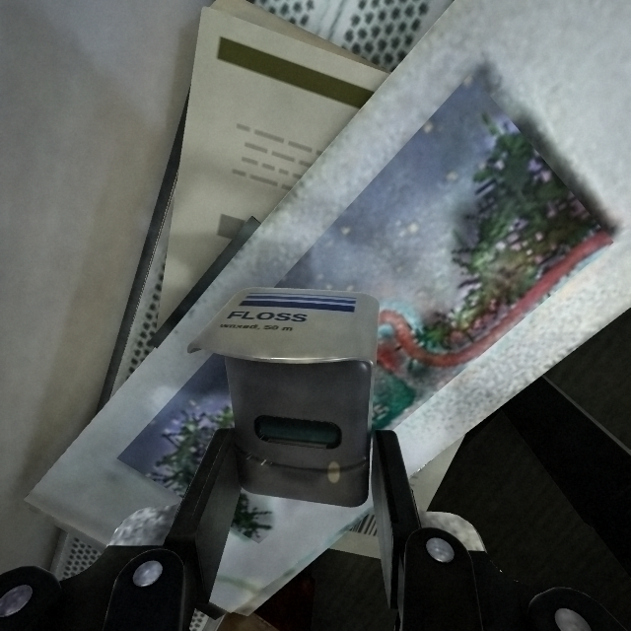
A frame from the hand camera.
I'd like the distance from the camera to pixel (500, 283).
Answer: 134 millimetres
Which is the far one, pixel (618, 110) or pixel (169, 411)?
Answer: pixel (169, 411)
How far is it from pixel (533, 271) over to pixel (105, 455)?
Answer: 192 millimetres
What's the extra depth of pixel (105, 455) beyond pixel (428, 228)?
Answer: 36 millimetres
What distance is pixel (533, 271) from the camera at?
Answer: 132 millimetres
